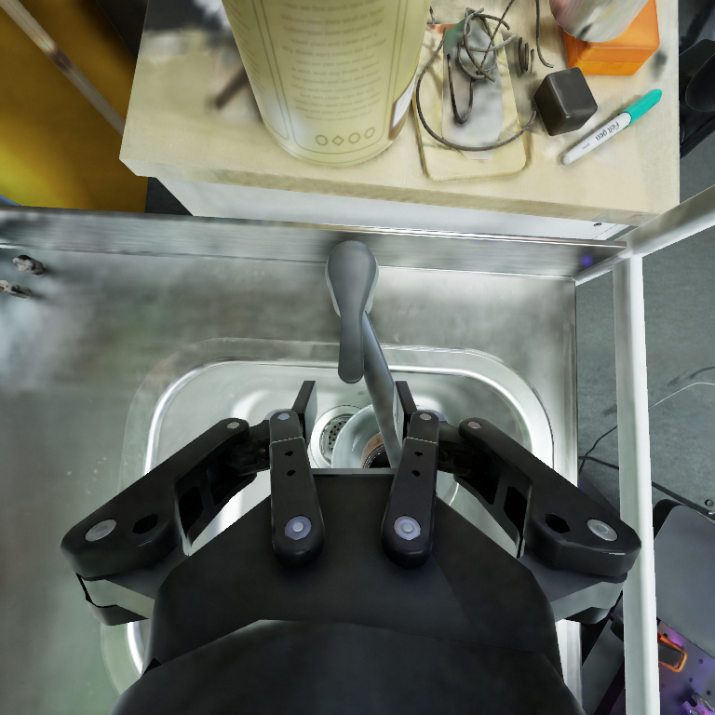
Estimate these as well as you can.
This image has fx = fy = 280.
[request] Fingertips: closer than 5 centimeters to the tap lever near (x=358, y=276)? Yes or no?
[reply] no
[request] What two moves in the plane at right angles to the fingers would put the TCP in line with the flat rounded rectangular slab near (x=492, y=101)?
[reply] right 15.5 centimeters and up 24.7 centimeters
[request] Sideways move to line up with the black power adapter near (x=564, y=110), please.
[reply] right 22.7 centimeters
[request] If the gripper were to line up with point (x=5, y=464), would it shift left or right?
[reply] left
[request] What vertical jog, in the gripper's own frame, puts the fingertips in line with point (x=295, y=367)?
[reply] down 3.7 centimeters
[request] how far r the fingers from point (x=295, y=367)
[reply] 16.0 centimeters
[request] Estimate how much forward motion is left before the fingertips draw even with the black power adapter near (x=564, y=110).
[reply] 22.6 centimeters
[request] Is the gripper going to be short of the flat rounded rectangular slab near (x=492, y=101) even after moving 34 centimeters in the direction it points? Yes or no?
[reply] no
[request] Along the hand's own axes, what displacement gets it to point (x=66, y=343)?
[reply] left 32.0 centimeters, down 1.1 centimeters and forward 14.6 centimeters
